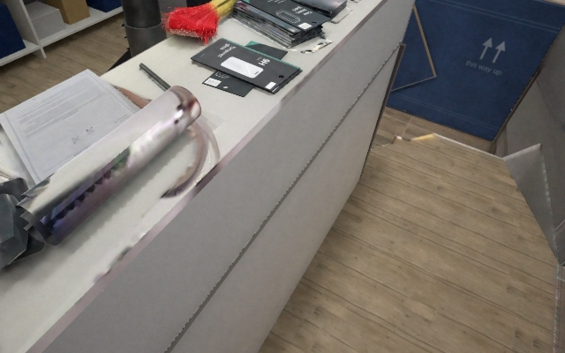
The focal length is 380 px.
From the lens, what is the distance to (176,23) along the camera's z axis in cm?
75.5

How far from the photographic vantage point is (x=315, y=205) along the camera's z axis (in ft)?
4.351

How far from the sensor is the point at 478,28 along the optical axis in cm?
210.8

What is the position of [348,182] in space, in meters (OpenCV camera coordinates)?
(0.316, 0.028, 1.813)

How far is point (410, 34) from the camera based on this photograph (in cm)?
228.3

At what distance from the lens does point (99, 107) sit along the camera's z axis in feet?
1.979

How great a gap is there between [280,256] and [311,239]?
0.395 m

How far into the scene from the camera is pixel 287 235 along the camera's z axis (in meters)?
1.127

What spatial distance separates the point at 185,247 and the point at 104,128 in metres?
0.217

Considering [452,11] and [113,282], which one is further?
[452,11]

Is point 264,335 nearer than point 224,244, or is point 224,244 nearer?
point 224,244

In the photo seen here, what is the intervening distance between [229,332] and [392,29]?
3.561 feet

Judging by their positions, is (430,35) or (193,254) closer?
(193,254)

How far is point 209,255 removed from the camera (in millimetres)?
662

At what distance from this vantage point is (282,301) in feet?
5.000

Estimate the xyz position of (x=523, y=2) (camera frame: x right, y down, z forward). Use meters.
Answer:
(1.231, -0.893, 1.933)

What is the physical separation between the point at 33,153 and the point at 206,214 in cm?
25.2

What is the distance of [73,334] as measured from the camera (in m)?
0.413

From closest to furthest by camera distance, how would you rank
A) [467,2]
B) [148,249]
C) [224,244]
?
[148,249]
[224,244]
[467,2]

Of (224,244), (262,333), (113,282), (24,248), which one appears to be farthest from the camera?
(262,333)

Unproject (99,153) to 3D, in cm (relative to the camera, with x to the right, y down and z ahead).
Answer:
(-22.3, -2.8, 45.9)

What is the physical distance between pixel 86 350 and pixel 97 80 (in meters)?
0.435

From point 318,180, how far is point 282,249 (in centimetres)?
24.5
